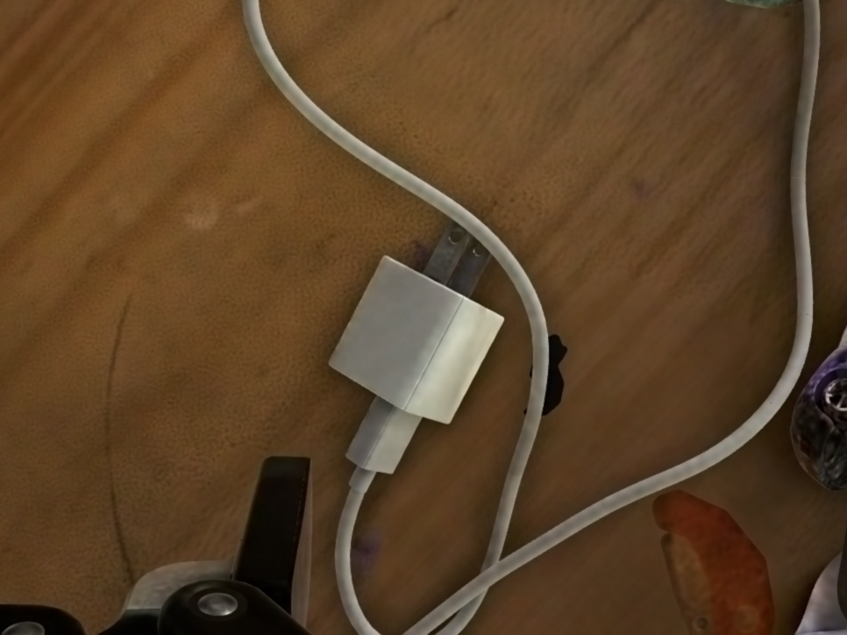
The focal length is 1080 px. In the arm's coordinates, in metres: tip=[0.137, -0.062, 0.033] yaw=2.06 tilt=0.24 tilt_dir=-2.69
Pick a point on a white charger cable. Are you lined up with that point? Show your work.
White charger cable: at (422, 189)
Spot straight below the gripper: (488, 405)
Error right in the picture ≈ -0.021 m
Error up in the picture ≈ 0.052 m
Picture right, in the arm's axes = (cos(yaw), sin(yaw)) = (cos(2.06), sin(2.06)) = (-0.470, 0.883)
Picture up, in the arm's axes = (-sin(yaw), cos(yaw)) = (-0.883, -0.470)
Move = error right × picture right + error up × picture up = -0.021 × (-0.470, 0.883) + 0.052 × (-0.883, -0.470) = (-0.036, -0.043) m
New position = tip + move = (0.137, -0.062) + (-0.036, -0.043) = (0.101, -0.105) m
Length of the move = √((-0.036)² + (-0.043)²) = 0.056 m
Lined up (within 0.02 m)? 0.056 ≥ 0.02, so no
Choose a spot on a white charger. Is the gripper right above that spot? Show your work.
White charger: at (421, 324)
Spot straight below the gripper: (488, 405)
Error right in the picture ≈ -0.020 m
Error up in the picture ≈ 0.022 m
Picture right, in the arm's axes = (cos(yaw), sin(yaw)) = (cos(2.06), sin(2.06)) = (-0.470, 0.883)
Picture up, in the arm's axes = (-sin(yaw), cos(yaw)) = (-0.883, -0.470)
Move = error right × picture right + error up × picture up = -0.020 × (-0.470, 0.883) + 0.022 × (-0.883, -0.470) = (-0.010, -0.028) m
New position = tip + move = (0.137, -0.062) + (-0.010, -0.028) = (0.127, -0.090) m
Length of the move = √((-0.010)² + (-0.028)²) = 0.030 m
Lined up (within 0.02 m)? 0.030 ≥ 0.02, so no
